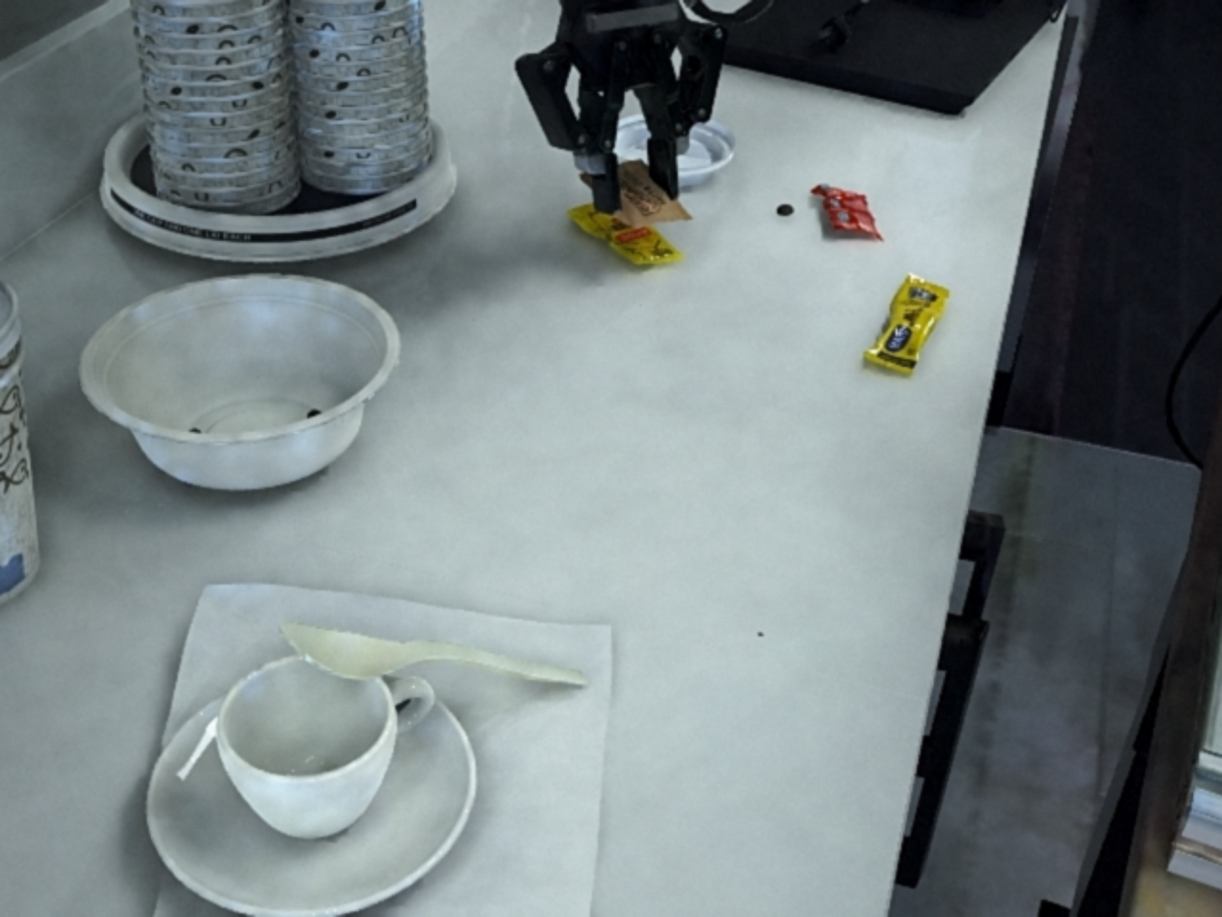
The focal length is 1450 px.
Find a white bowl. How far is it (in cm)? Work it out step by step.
Position in the image: (153, 379)
Opposite edges: (78, 381), (387, 381)
Apparent size = 387 - 78 = 309 px
Actual size ~ 14.6 cm
Distance from the camera = focal length * actual size / apparent size = 1450 * 14.6 / 309 = 68.5 cm
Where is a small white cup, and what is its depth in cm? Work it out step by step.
Position in the image: (283, 761)
Opposite edges: (237, 682), (383, 776)
Apparent size = sqrt((383 - 237)**2 + (776 - 682)**2) = 174 px
Actual size ~ 6.5 cm
Distance from the camera = focal length * actual size / apparent size = 1450 * 6.5 / 174 = 54.2 cm
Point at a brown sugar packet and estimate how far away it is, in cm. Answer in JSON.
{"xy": [640, 191], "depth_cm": 89.5}
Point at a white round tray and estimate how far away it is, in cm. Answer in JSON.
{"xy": [125, 153], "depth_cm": 95.8}
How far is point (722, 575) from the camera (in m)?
0.669
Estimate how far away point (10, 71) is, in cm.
86.4
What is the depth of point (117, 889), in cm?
52.1
